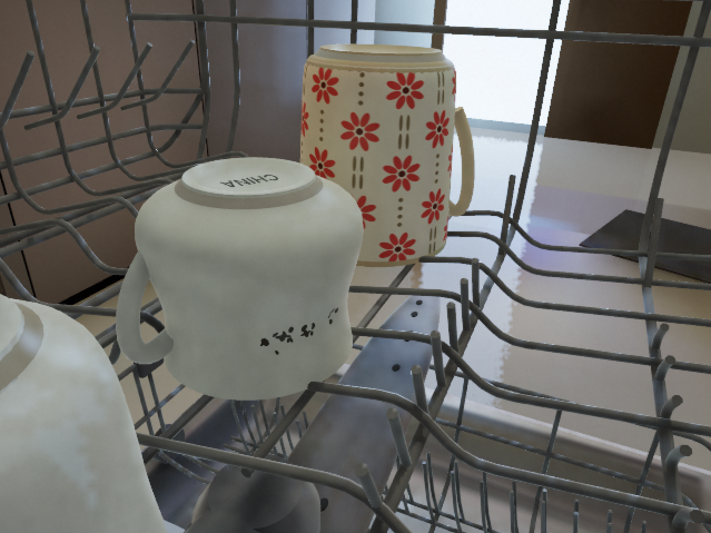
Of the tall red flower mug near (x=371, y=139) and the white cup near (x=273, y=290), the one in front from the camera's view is the white cup.
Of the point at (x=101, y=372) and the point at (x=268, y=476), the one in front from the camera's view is the point at (x=101, y=372).
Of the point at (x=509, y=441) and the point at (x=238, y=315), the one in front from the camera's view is the point at (x=238, y=315).
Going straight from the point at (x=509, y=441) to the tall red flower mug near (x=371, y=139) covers 13.0 inches.
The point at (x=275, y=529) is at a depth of 6.3 inches.
